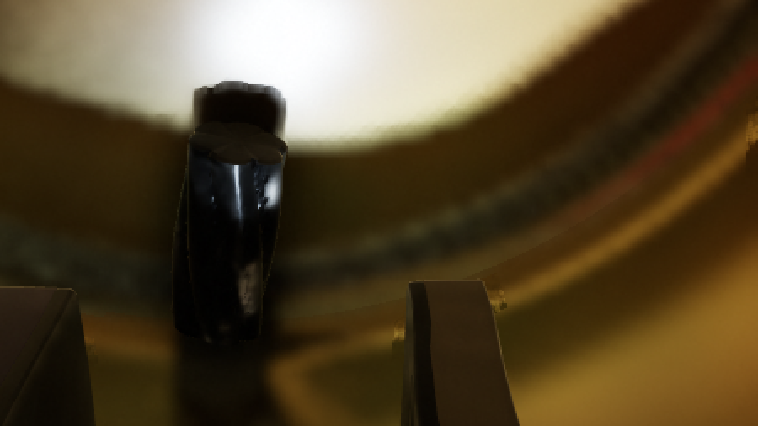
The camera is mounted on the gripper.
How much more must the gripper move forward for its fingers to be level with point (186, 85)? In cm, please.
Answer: 9.0
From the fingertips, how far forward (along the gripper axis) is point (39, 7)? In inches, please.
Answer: 3.4
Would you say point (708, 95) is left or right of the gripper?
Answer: right
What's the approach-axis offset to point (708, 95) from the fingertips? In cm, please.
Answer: 8.9
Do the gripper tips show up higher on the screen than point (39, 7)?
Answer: no
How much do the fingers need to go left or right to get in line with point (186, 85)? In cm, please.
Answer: left 1.6
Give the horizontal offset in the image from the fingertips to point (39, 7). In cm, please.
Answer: left 3.9
